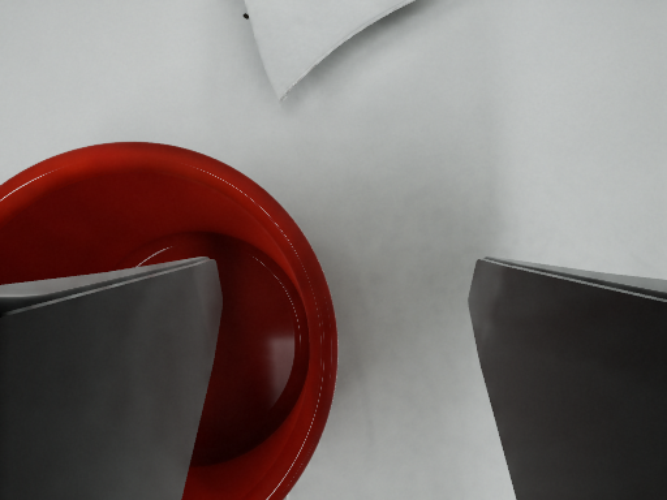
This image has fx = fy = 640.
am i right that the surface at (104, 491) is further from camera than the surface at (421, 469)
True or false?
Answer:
false
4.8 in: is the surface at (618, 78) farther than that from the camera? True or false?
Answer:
true
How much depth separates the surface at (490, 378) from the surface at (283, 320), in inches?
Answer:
4.4
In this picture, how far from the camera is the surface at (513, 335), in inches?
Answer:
3.6
